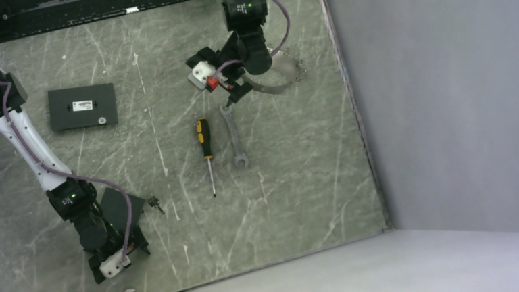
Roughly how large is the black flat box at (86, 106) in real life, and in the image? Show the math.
Physical span ≈ 15.9 cm
Edge pixels: (50, 111), (116, 103)
Span in the image = √((116 − 50)² + (111 − 103)²) = 66 px
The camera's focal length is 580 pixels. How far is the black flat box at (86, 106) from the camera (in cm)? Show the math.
Depth = focal length × physical span / span in the image = 580 × 15.9 / 66 = 139.7 cm
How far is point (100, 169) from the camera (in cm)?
142.8
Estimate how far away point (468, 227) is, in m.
1.068
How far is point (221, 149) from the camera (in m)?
1.461
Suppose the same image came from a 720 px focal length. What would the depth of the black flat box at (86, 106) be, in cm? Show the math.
Depth = focal length × physical span / span in the image = 720 × 15.9 / 66 = 173.5 cm
